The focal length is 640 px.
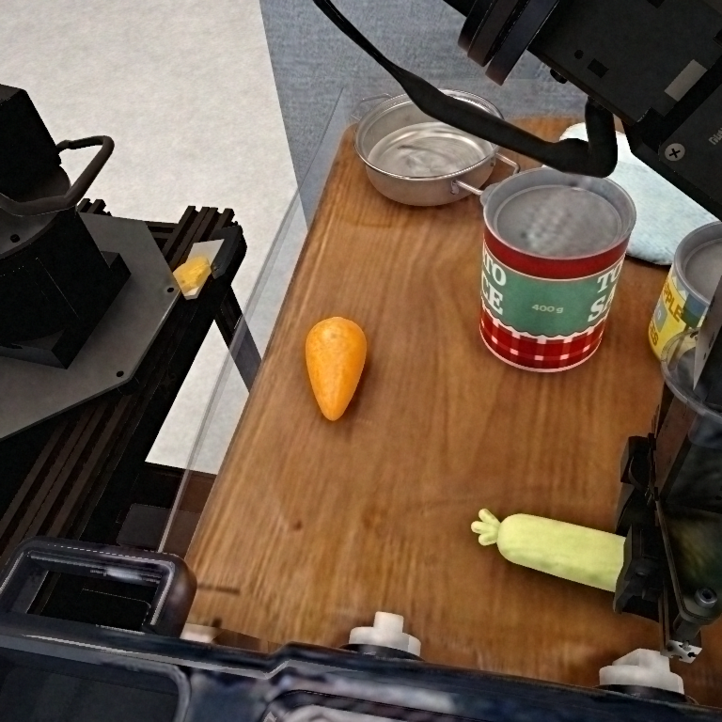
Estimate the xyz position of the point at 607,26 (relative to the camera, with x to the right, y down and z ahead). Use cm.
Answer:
(5.1, -6.9, 13.1)

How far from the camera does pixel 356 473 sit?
31.4cm

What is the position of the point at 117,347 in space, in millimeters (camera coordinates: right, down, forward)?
(-158, -9, 413)

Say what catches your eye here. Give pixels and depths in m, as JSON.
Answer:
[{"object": "orange toy carrot", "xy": [345, 348], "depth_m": 0.325}]

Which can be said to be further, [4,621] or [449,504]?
[449,504]

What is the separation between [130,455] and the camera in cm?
42.9

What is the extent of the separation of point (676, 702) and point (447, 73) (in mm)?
501

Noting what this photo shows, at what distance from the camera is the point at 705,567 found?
187 mm

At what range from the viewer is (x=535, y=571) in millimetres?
276

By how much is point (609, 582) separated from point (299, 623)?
0.129 m

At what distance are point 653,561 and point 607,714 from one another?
0.051 m

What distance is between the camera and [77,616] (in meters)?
0.558

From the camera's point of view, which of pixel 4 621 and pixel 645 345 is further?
pixel 645 345

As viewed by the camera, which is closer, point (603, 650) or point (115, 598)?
point (603, 650)

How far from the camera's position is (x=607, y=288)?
294mm

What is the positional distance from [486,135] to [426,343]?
0.587 feet

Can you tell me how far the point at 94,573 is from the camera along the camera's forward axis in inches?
10.49

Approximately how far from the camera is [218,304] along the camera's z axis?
51.1cm
